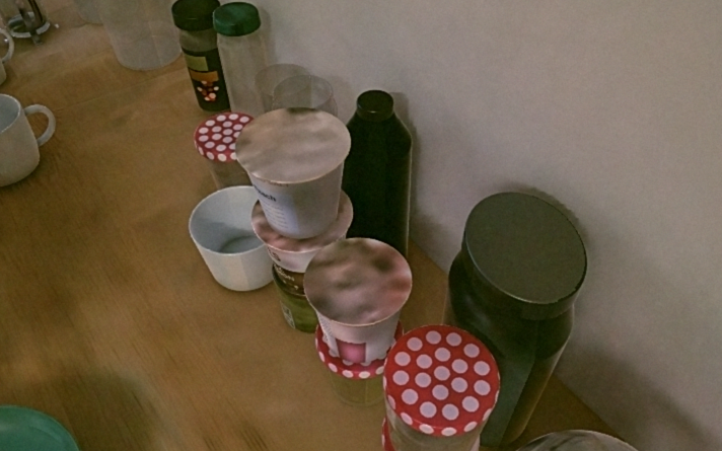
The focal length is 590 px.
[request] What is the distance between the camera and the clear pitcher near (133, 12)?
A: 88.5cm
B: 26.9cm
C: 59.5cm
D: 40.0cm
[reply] A
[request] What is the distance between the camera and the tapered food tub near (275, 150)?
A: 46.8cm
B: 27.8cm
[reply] A
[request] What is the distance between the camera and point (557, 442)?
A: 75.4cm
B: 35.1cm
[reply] B
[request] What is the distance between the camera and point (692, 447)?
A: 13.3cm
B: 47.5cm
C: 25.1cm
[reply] B
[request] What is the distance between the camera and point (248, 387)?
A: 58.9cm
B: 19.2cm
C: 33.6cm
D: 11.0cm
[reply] A
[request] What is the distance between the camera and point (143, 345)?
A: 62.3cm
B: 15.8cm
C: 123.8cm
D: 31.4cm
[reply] A
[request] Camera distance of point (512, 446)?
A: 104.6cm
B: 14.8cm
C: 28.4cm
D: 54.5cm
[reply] D
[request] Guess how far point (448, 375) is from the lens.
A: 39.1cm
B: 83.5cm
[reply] A
